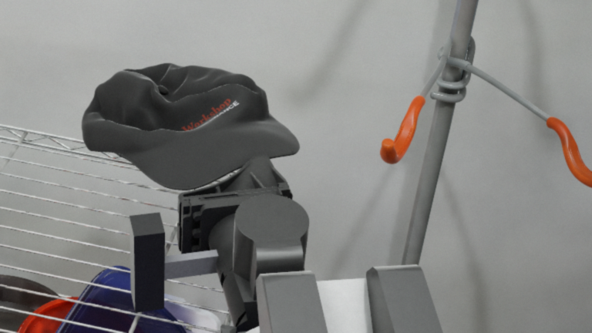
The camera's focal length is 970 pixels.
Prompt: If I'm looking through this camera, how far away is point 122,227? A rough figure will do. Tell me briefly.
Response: Its depth is about 1.7 meters.

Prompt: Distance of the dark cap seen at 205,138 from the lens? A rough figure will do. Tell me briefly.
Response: 1.0 meters, roughly.

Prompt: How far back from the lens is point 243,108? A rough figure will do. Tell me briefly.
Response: Depth: 1.0 meters.

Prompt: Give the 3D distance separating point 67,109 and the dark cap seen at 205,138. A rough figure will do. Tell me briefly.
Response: About 0.7 meters, straight-line.

